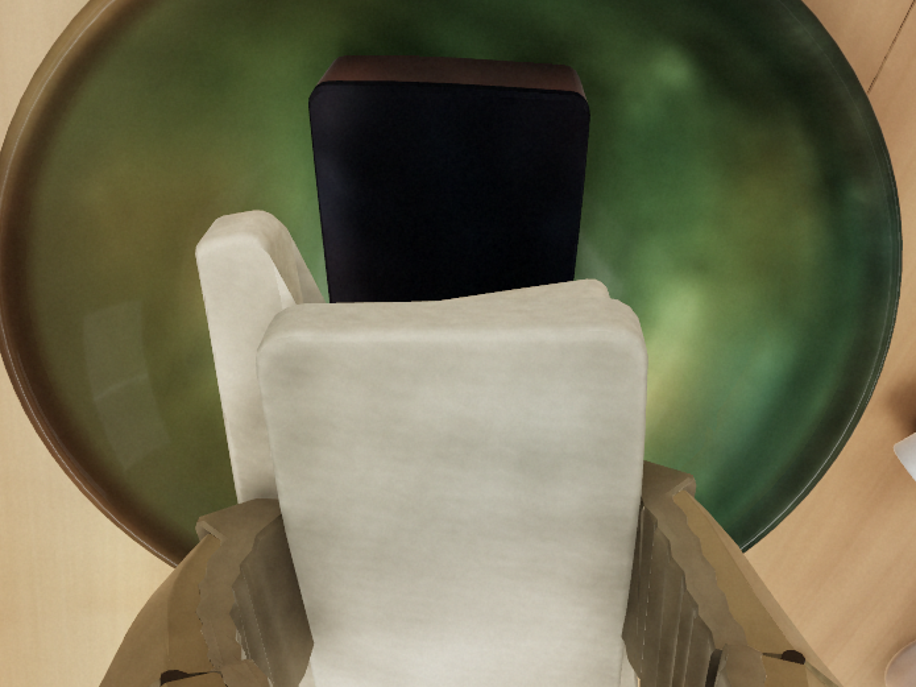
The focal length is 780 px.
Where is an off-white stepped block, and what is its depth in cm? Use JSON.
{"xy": [467, 582], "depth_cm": 12.9}
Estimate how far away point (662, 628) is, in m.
0.118
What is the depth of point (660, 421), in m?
0.233
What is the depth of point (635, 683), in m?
0.160
